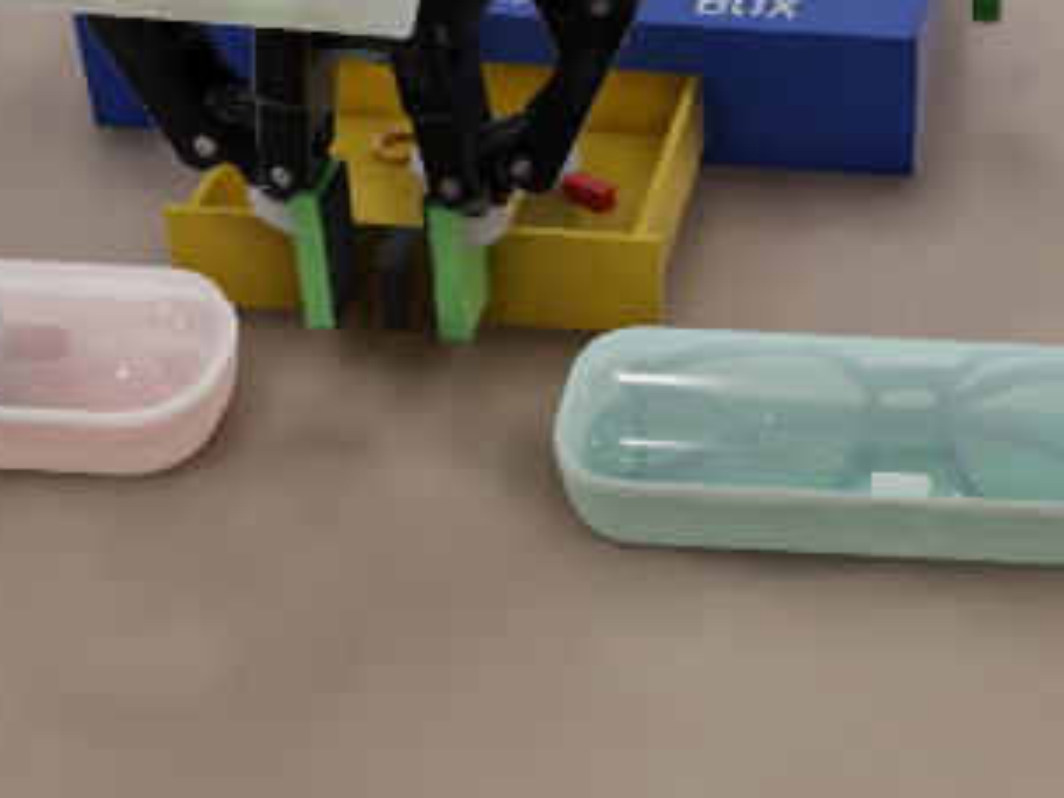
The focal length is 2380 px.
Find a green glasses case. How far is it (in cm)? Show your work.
Position in the image: (827, 442)
Opposite edges: (900, 556), (910, 339)
Apparent span = √((910 − 900)² + (556 − 339)²) = 217 px
Real span ≈ 5.2 cm
Distance = focal length × real span ÷ apparent span = 2380 × 5.2 ÷ 217 = 57.0 cm
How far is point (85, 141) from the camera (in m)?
0.70
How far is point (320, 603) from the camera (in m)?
0.54
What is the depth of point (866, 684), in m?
0.52
